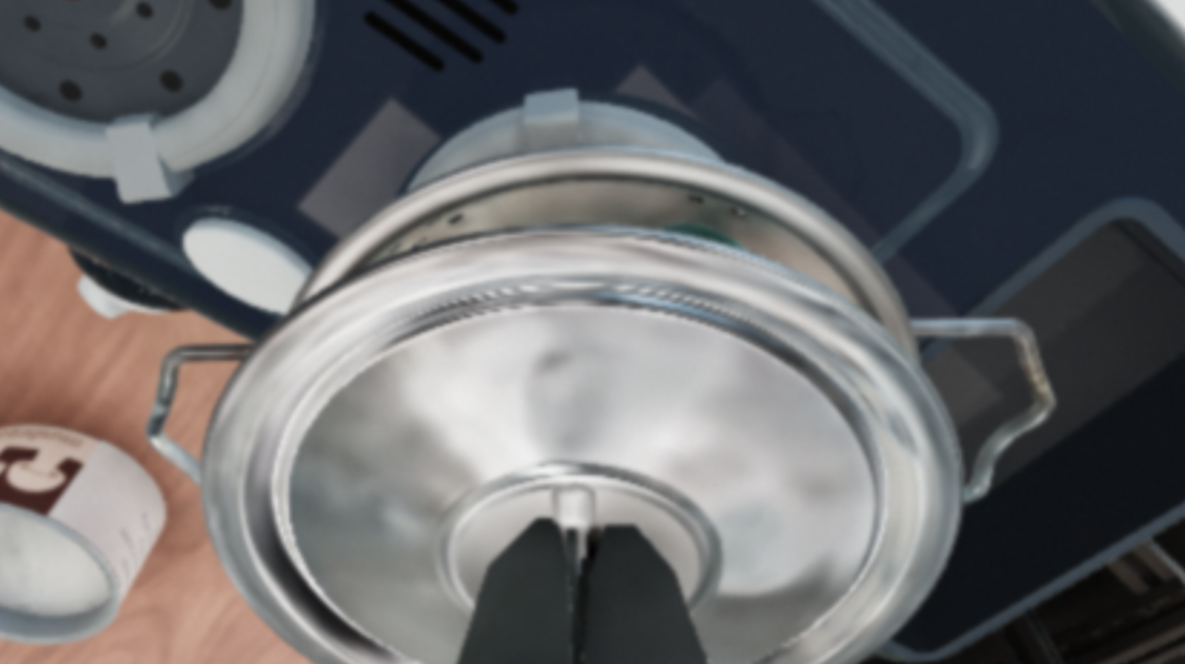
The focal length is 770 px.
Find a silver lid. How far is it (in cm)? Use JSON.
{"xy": [333, 439], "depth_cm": 9.6}
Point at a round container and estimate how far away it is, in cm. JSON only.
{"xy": [70, 550], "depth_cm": 23.8}
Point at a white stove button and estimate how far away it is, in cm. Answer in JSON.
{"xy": [273, 264], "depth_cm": 15.7}
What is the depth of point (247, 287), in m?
0.160
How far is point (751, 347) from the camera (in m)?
0.088
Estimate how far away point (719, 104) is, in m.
0.144
